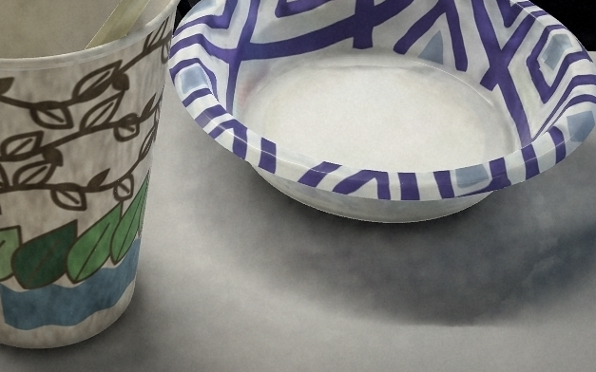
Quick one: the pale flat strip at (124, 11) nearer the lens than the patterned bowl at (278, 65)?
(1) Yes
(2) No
1

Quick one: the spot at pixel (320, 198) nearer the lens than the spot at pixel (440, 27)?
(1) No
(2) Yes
2

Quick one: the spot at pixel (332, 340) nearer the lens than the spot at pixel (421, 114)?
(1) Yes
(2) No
1

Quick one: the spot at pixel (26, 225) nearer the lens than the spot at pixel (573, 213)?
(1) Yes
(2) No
1

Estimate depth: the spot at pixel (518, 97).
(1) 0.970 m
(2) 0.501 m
2

